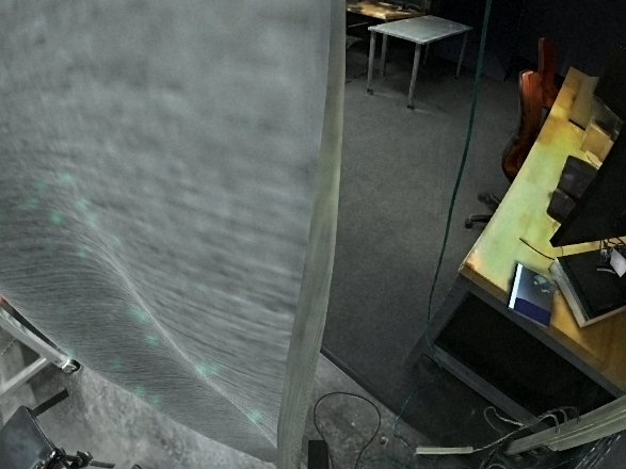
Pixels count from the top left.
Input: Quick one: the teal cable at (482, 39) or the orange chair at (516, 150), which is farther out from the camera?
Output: the orange chair
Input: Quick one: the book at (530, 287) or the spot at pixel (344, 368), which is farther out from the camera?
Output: the spot at pixel (344, 368)
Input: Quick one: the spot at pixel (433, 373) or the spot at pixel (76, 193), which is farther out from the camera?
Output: the spot at pixel (433, 373)
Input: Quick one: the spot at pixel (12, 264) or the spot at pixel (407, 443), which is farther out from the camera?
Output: the spot at pixel (407, 443)
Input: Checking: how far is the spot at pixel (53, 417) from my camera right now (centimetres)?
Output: roughly 115.3 centimeters
